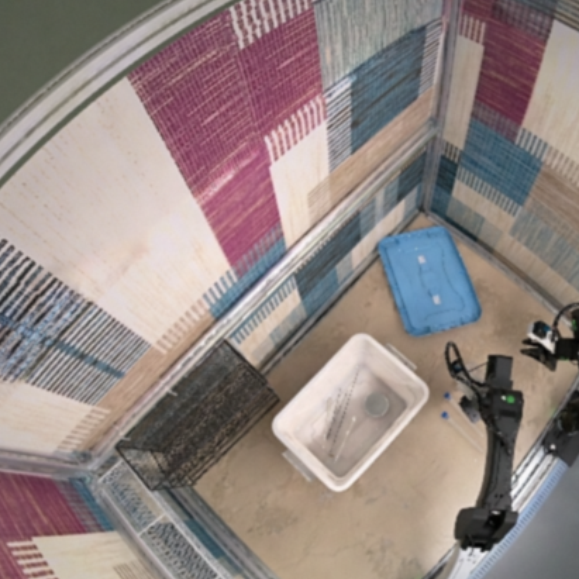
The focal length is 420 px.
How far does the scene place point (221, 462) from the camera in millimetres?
1074

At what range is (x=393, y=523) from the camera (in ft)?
3.098

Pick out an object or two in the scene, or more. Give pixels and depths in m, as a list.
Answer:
- white plastic storage bin (375, 372): 1.107 m
- blue bin lid (431, 282): 1.207 m

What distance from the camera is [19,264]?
385 mm

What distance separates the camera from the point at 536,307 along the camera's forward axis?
1140 millimetres

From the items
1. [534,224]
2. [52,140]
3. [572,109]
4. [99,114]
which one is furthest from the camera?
[534,224]

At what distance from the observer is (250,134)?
0.559 m

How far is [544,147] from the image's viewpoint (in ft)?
2.690

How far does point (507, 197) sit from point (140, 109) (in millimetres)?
1001

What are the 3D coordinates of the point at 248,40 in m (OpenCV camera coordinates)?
(-0.043, -0.298, 0.439)

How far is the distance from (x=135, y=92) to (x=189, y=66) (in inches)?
2.70

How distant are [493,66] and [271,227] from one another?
0.620 metres

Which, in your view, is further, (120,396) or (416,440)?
(416,440)

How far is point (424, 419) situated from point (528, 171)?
70.2 centimetres

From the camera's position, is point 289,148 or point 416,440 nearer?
point 289,148

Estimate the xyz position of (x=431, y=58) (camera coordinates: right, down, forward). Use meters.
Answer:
(0.321, -0.520, 0.810)

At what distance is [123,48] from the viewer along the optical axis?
0.331 meters

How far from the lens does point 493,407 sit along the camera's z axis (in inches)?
28.12
